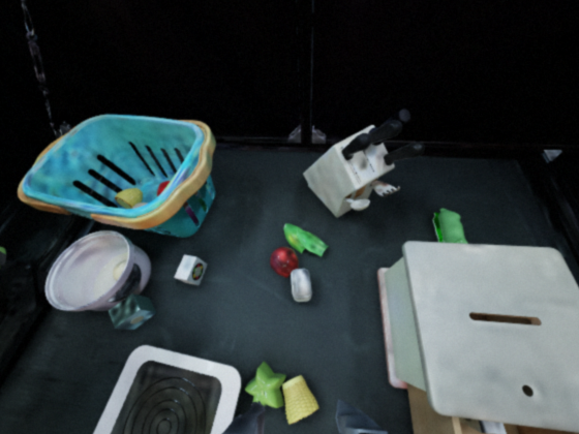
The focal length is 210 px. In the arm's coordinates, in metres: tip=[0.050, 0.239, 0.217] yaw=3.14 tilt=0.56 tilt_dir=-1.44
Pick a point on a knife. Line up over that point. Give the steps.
Knife: pixel (348, 153)
Going straight down, the gripper lands at: (304, 366)
Error right in the picture: about 0.063 m
Error up in the picture: about 0.232 m
Picture right, in the arm's axes = (cos(yaw), sin(yaw)) = (cos(3.14), sin(3.14)) = (-1.000, 0.002)
Picture up, in the arm's axes = (-sin(yaw), cos(yaw)) = (-0.002, -1.000)
Move = error right * picture right + error up * picture up = 0.063 * (-1.000, 0.002) + 0.232 * (-0.002, -1.000) = (-0.063, -0.232) m
Target = tip + move = (0.050, 0.239) + (-0.063, -0.232) = (-0.013, 0.007) m
Length of the move = sqrt((-0.063)^2 + (-0.232)^2) = 0.240 m
Already lined up (within 0.02 m)? 0.240 >= 0.02, so no
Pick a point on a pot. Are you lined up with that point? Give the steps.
Pot: pixel (70, 277)
Going straight down, the gripper lands at: (304, 366)
Error right in the picture: about -0.357 m
Error up in the picture: about 0.117 m
Picture right, in the arm's axes = (cos(yaw), sin(yaw)) = (cos(3.14), sin(3.14)) = (-1.000, 0.002)
Picture up, in the arm's axes = (-sin(yaw), cos(yaw)) = (-0.002, -1.000)
Move = error right * picture right + error up * picture up = -0.357 * (-1.000, 0.002) + 0.117 * (-0.002, -1.000) = (0.357, -0.118) m
Target = tip + move = (0.050, 0.239) + (0.357, -0.118) = (0.407, 0.121) m
Length of the move = sqrt(0.357^2 + (-0.118)^2) = 0.376 m
Lined up (within 0.02 m)? 0.376 >= 0.02, so no
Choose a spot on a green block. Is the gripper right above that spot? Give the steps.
Green block: pixel (136, 310)
Going straight down, the gripper lands at: (304, 366)
Error right in the picture: about -0.231 m
Error up in the picture: about 0.068 m
Picture right, in the arm's axes = (cos(yaw), sin(yaw)) = (cos(3.14), sin(3.14)) = (-1.000, 0.002)
Picture up, in the arm's axes = (-sin(yaw), cos(yaw)) = (-0.002, -1.000)
Move = error right * picture right + error up * picture up = -0.231 * (-1.000, 0.002) + 0.068 * (-0.002, -1.000) = (0.231, -0.068) m
Target = tip + move = (0.050, 0.239) + (0.231, -0.068) = (0.281, 0.171) m
Length of the move = sqrt(0.231^2 + (-0.068)^2) = 0.241 m
Lined up (within 0.02 m)? 0.241 >= 0.02, so no
